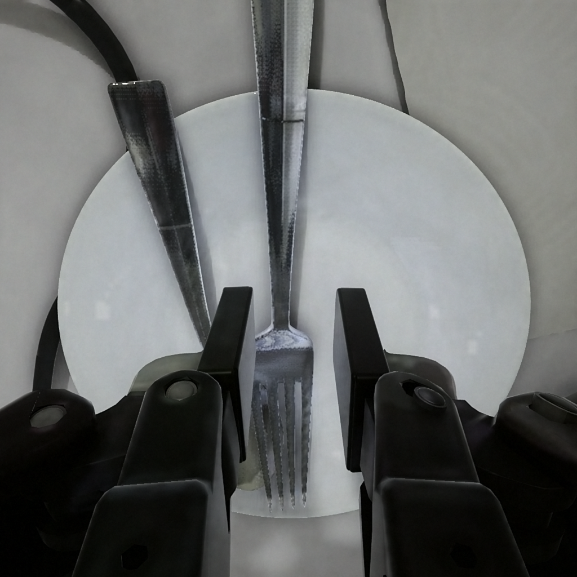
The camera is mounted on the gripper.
please estimate depth for the silver fork at 283,117
Use millimeters.
It's roughly 135 mm from the lens.
So how far away from us is the silver spoon at 163,189 in this picture? Use millimeters.
About 145 mm from the camera.
Which of the spot at pixel 525,462 and the spot at pixel 403,233 is at the front, depth-wise?
Closer: the spot at pixel 525,462
